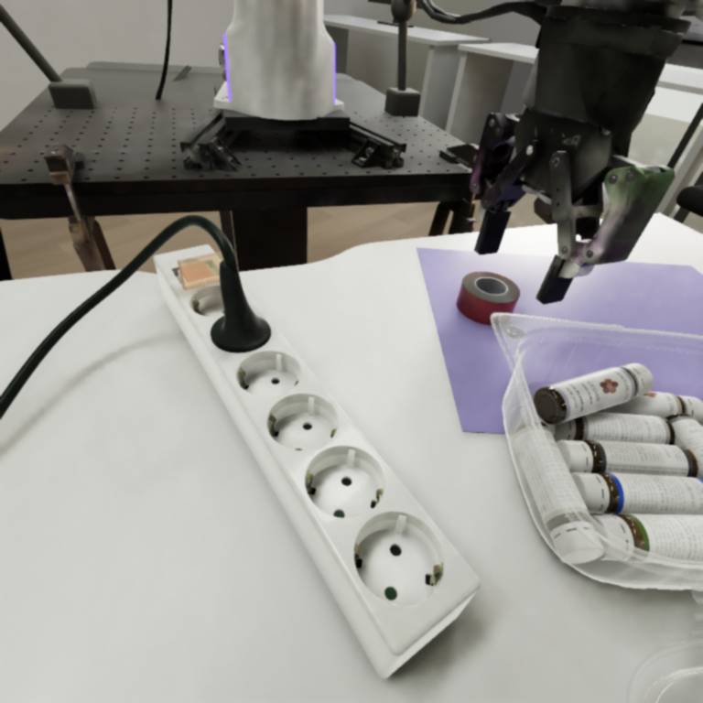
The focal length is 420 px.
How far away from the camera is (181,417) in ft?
0.904

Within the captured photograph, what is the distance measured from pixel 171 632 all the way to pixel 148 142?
0.598m

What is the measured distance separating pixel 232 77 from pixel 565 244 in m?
0.495

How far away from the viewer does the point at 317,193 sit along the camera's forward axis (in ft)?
1.777

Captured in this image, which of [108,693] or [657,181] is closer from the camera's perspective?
[108,693]

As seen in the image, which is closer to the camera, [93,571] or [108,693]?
[108,693]

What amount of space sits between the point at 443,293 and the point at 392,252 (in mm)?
91

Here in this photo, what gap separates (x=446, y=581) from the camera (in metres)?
0.172

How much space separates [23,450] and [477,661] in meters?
0.271

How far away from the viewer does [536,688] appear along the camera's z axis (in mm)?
182

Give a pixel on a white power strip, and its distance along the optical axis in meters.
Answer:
(384, 568), 0.190 meters

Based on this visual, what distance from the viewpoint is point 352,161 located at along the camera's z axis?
57.7 cm

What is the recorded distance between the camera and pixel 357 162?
0.573m

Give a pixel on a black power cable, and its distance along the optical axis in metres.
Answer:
(48, 340), 0.274 metres

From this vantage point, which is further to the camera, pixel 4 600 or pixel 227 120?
pixel 227 120

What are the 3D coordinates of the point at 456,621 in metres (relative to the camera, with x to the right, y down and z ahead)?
(0.050, 0.128, 0.199)

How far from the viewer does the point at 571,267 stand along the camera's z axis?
0.284 meters

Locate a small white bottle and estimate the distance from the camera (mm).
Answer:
(599, 383), 256 mm

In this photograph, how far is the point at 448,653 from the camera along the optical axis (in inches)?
7.44

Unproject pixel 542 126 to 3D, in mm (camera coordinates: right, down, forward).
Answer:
(129, -152, 282)
